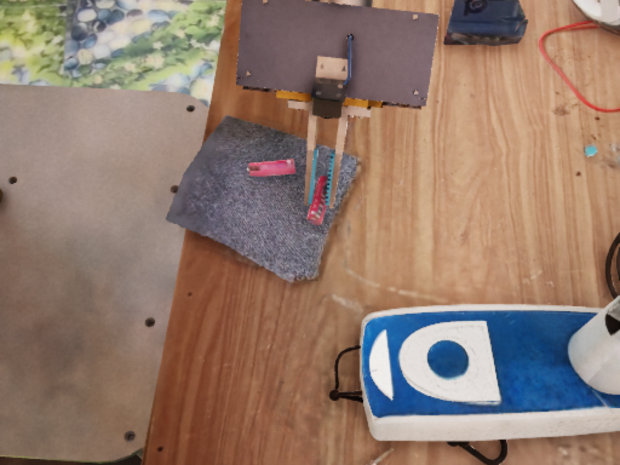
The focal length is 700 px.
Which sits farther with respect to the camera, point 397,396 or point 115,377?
point 115,377

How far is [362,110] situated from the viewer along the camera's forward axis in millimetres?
587

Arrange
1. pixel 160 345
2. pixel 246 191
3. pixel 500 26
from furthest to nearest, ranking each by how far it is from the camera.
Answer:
1. pixel 160 345
2. pixel 500 26
3. pixel 246 191

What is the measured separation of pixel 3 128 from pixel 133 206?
244 millimetres

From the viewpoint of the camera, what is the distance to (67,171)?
98.2cm

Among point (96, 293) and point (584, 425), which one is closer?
point (584, 425)

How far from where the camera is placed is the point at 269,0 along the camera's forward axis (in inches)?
22.39

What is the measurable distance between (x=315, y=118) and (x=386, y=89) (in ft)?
0.214

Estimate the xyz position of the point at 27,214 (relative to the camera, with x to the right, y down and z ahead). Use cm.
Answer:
(-38.3, -2.4, 94.9)

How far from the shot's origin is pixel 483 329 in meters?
0.568

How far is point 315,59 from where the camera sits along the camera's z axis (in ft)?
1.894

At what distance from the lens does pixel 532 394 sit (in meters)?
0.544

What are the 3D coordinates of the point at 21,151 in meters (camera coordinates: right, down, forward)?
(-0.411, -0.115, 0.998)

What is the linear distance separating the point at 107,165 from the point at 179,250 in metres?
0.176

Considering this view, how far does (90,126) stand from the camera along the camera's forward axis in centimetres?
101.8

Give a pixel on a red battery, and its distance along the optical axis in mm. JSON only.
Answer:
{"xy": [290, 170], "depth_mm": 678}

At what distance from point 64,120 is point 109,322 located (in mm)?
332

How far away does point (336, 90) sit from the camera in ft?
1.847
